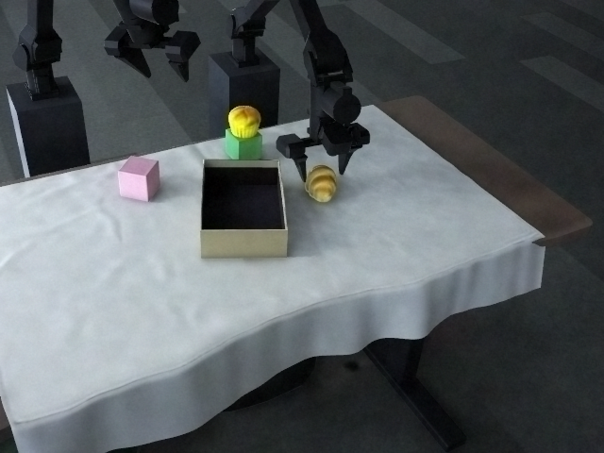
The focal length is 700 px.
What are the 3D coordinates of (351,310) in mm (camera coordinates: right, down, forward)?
(87, 149, 1236)

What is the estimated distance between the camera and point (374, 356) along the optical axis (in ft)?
6.87

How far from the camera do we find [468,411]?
1991mm

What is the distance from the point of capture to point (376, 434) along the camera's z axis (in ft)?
6.27

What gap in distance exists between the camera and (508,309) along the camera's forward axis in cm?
234.0

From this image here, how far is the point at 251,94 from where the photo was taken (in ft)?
5.86

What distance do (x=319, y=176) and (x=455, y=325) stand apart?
1.03m

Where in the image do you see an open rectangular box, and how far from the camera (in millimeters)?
(256, 211), 1405 millimeters

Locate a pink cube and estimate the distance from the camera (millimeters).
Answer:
[136, 176], 1380 millimeters

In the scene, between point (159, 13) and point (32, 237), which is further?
point (32, 237)

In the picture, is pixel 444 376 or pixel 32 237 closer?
pixel 32 237

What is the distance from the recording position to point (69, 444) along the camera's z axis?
3.346ft

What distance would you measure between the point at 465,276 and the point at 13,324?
80.2 cm

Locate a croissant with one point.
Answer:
(325, 176)

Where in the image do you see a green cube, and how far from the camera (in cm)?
(252, 152), 154.3 cm

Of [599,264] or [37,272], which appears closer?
[37,272]

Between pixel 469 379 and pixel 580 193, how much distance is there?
4.006 ft

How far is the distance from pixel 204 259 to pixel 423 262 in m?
0.41

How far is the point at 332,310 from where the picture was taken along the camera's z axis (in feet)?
4.01

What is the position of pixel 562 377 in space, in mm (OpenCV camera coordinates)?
(784, 457, 2114)

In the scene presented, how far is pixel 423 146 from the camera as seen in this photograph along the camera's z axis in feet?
5.43
